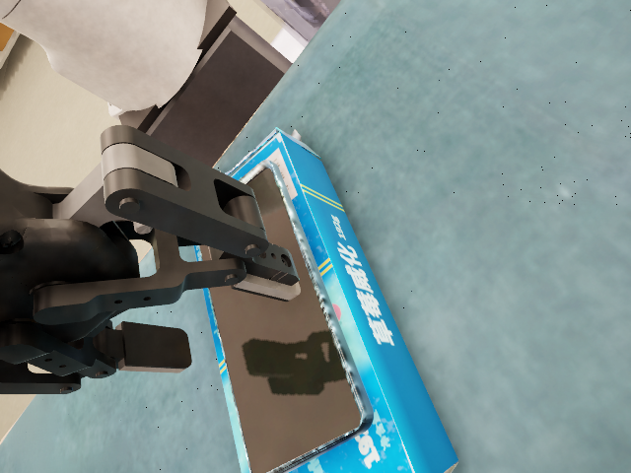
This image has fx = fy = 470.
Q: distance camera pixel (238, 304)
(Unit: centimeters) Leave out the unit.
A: 26.6
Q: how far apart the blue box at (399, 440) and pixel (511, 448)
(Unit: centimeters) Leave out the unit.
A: 5.6
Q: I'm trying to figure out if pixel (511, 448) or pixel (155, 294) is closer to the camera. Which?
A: pixel (155, 294)
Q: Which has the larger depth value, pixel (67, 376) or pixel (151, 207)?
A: pixel (67, 376)
